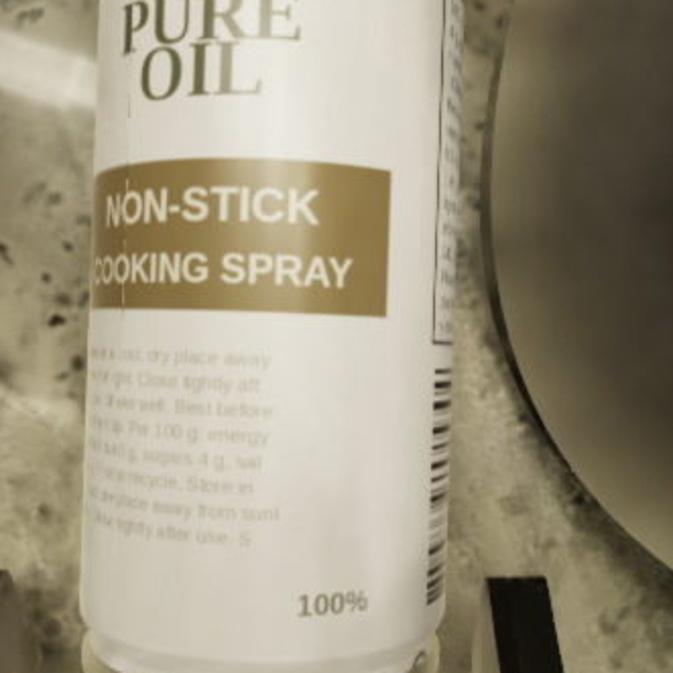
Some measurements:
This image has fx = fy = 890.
- Is it more than 0.08m from the camera to point (x=94, y=417)?
= Yes
- Where along the depth axis is point (x=352, y=397), counting from the camera (m)?
= 0.106
- distance from point (x=657, y=171) to point (x=505, y=432) (m)?
= 0.082
- How far does point (x=352, y=397) sit from point (x=94, y=417) (m)?
= 0.035
- Point (x=505, y=432) vs point (x=488, y=643): is the first one farther from the camera?
= Yes
- What's the camera's distance to point (x=251, y=53) (m)?
= 0.104
